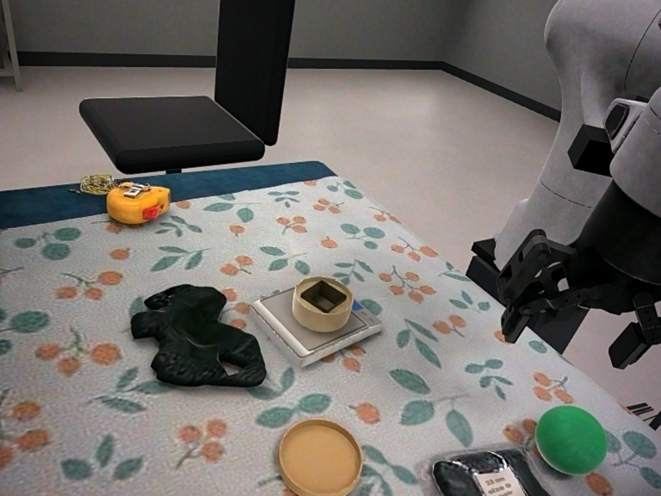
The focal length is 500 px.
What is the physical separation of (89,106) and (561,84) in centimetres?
141.4

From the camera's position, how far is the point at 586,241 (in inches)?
13.54

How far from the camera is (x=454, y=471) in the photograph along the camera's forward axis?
17.04 inches

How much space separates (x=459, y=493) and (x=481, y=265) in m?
0.418

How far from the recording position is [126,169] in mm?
1349

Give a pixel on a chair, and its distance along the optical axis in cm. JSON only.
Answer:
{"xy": [244, 110], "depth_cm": 166.5}

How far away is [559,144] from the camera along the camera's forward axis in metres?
0.656

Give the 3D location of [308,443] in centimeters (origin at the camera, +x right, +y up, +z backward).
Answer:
(-2.0, -17.7, -45.0)

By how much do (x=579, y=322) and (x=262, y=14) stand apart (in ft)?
3.964

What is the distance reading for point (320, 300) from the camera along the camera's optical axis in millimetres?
588

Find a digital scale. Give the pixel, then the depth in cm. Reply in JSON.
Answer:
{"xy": [308, 346], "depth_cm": 53.0}

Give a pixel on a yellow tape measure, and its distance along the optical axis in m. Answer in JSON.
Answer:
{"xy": [120, 201], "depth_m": 0.664}

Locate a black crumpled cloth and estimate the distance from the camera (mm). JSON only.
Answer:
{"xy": [189, 349], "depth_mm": 486}

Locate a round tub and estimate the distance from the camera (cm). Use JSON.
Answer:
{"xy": [333, 302], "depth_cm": 58.5}

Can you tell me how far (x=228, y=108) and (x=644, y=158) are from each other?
5.342ft

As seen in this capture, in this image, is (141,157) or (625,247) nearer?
(625,247)

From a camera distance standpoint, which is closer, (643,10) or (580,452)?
(580,452)

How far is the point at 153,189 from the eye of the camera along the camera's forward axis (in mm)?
706

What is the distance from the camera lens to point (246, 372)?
0.478 metres

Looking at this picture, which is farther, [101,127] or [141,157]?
[101,127]

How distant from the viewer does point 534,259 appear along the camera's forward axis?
35.4 centimetres

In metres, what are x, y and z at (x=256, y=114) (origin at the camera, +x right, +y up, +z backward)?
(-0.241, 0.433, -1.608)

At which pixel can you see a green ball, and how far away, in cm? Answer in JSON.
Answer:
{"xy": [585, 445], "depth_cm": 44.1}
